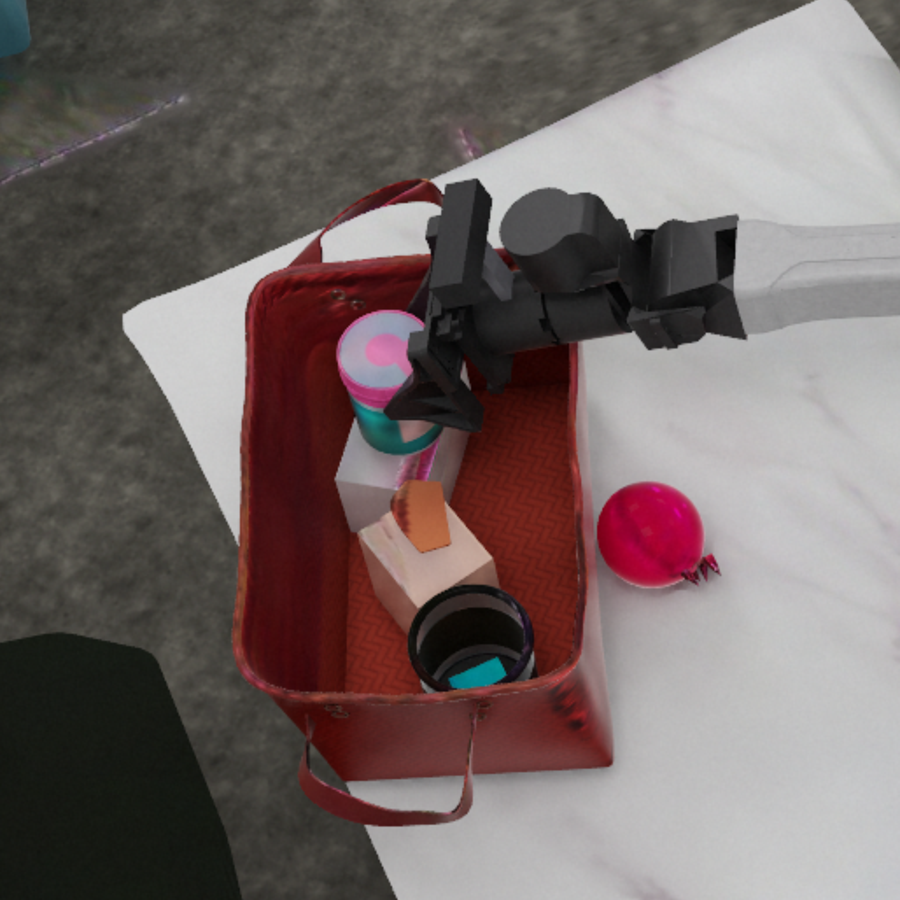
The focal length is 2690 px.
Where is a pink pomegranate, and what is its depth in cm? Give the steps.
Pixel: (666, 545)
Edges: (633, 483), (668, 585)
Apparent size = √((668 - 633)² + (585 - 483)²) = 108 px
Real size ≈ 7.8 cm
Depth = focal length · real size / apparent size = 2690 · 7.8 / 108 = 194.3 cm
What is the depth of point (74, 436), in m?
3.081
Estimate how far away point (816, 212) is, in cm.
221.7
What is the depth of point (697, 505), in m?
2.055
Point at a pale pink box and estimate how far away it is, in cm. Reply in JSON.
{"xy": [412, 559], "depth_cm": 195.0}
